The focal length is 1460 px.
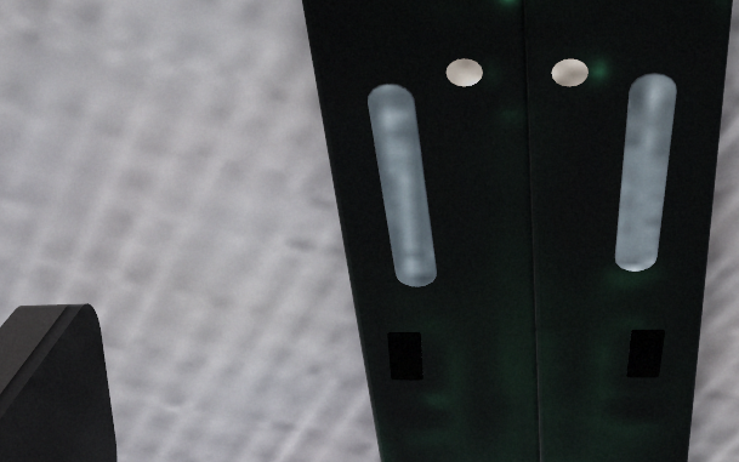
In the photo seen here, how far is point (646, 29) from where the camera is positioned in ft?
0.68

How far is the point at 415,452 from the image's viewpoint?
11.40 inches

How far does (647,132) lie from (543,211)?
0.078 feet

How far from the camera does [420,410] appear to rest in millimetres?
279

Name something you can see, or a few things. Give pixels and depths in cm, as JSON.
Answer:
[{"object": "long black bar", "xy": [499, 93], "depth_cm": 21.9}]

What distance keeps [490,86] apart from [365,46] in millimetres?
20

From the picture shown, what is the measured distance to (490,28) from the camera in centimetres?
21.0

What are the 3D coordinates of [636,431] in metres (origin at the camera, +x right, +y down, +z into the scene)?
(0.052, 0.039, 0.280)

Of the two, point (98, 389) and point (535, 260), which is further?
point (535, 260)

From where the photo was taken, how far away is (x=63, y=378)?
0.457ft

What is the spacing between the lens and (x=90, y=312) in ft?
0.49

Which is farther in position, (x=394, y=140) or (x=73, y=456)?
(x=394, y=140)

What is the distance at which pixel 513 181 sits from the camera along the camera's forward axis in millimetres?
232

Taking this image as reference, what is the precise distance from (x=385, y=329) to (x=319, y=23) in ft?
0.23

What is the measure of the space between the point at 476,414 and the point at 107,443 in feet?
0.45

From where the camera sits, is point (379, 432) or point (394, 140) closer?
point (394, 140)

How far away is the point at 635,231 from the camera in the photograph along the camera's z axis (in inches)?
9.39

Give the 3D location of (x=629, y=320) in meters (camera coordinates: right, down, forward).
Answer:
(0.046, 0.016, 0.256)
